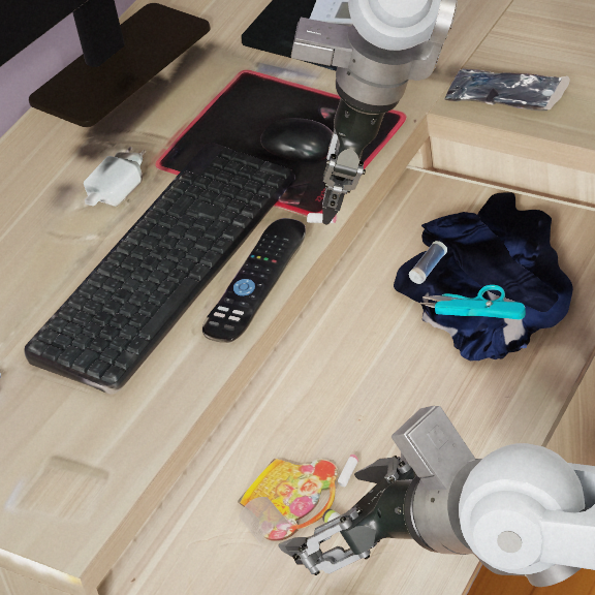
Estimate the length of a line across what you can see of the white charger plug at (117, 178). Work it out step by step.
True span ≈ 5.4 cm
Edges: (101, 162), (131, 192)
Span in the image = sqrt((131 - 101)^2 + (192 - 162)^2) = 42 px
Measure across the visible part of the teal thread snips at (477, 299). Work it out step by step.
True span ≈ 11.6 cm
Edges: (422, 296), (522, 303)
Span in the image = sqrt((522 - 422)^2 + (303 - 296)^2) = 100 px
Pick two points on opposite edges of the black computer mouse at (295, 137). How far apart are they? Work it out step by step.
True span ≈ 5.1 cm
Edges: (290, 160), (300, 118)
Span in the image = sqrt((300 - 290)^2 + (160 - 118)^2) = 43 px
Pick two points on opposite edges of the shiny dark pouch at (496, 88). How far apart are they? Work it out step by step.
True span ≈ 14.1 cm
Edges: (450, 85), (562, 94)
Span in the image = sqrt((562 - 450)^2 + (94 - 85)^2) = 112 px
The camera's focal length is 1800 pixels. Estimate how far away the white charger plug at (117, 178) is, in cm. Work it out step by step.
Depth = focal length * true span / span in the image = 1800 * 5.4 / 42 = 231.4 cm
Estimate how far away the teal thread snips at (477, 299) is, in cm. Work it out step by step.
Depth = focal length * true span / span in the image = 1800 * 11.6 / 100 = 208.8 cm
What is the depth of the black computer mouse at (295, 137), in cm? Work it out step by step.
Depth = focal length * true span / span in the image = 1800 * 5.1 / 43 = 213.5 cm
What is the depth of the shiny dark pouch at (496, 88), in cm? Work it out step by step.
Depth = focal length * true span / span in the image = 1800 * 14.1 / 112 = 226.6 cm
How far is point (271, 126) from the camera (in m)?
2.180
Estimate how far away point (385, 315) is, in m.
2.077
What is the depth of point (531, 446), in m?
1.365
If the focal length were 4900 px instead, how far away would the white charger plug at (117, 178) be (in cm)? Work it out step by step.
Depth = focal length * true span / span in the image = 4900 * 5.4 / 42 = 630.0 cm
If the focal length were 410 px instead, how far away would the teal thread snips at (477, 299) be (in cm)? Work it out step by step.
Depth = focal length * true span / span in the image = 410 * 11.6 / 100 = 47.6 cm
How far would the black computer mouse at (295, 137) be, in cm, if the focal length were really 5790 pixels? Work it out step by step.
Depth = focal length * true span / span in the image = 5790 * 5.1 / 43 = 686.7 cm
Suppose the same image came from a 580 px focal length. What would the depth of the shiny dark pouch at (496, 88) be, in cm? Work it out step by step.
Depth = focal length * true span / span in the image = 580 * 14.1 / 112 = 73.0 cm
